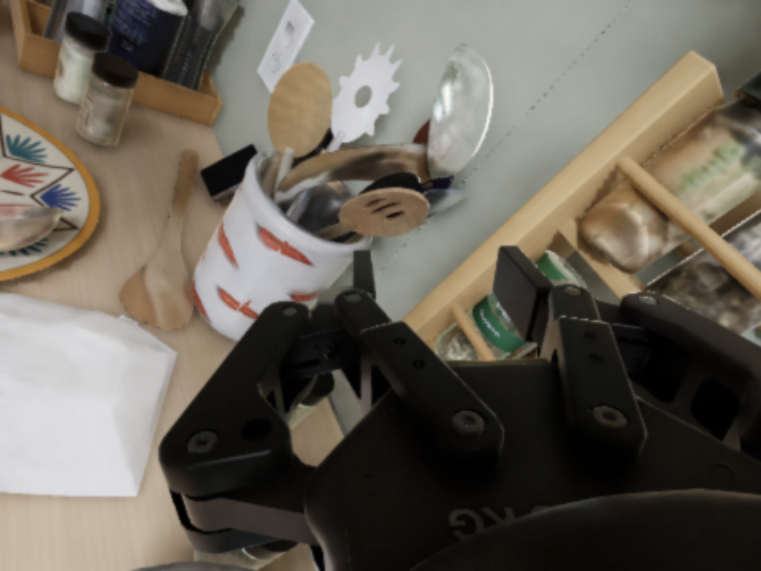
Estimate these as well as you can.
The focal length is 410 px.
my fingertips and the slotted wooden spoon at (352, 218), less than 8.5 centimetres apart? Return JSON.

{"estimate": false}

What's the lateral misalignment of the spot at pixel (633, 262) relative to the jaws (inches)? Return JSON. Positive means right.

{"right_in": 4.8}

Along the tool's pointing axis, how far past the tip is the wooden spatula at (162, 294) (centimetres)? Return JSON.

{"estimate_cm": 23.7}

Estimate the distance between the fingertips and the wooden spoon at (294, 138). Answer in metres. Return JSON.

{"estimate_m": 0.258}

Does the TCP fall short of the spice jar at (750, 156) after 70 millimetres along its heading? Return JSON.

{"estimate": false}

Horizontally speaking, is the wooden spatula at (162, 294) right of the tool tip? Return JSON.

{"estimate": false}

